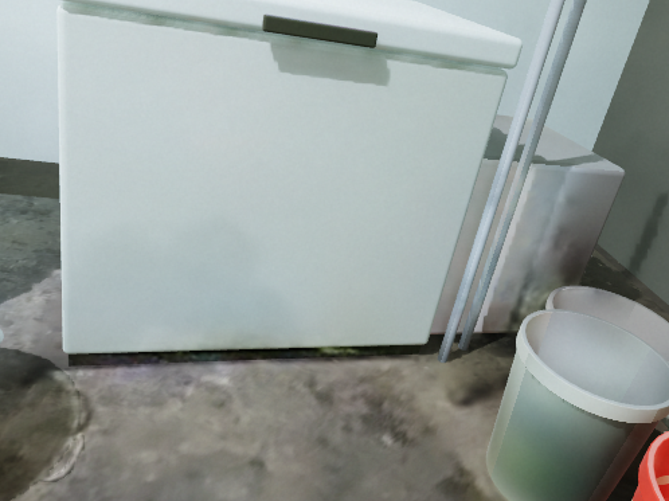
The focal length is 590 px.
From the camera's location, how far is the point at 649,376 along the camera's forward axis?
3.953 ft

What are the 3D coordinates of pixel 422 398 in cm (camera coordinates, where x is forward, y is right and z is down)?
(147.0, 21.9, 36.0)

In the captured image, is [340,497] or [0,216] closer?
[340,497]

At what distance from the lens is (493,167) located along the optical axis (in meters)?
1.478

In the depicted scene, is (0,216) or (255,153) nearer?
(255,153)

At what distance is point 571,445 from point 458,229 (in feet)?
1.789

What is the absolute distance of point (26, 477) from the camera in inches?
42.94

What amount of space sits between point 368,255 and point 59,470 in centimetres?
75.7

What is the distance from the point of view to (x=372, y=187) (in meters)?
1.309

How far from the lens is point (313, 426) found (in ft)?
4.340

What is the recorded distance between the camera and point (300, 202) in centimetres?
128.0

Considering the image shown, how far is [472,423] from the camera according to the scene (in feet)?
4.660

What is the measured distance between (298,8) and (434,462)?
0.965 m

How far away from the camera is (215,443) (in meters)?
1.232

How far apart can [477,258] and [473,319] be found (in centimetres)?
24.1

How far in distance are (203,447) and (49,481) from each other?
278 millimetres

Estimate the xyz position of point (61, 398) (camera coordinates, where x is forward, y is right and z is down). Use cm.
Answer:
(126.7, -56.9, 30.6)

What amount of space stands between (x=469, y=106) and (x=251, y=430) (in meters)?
0.837

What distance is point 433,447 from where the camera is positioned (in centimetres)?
132.9

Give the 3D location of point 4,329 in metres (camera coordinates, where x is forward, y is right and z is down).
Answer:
(1.422, -0.772, 0.183)
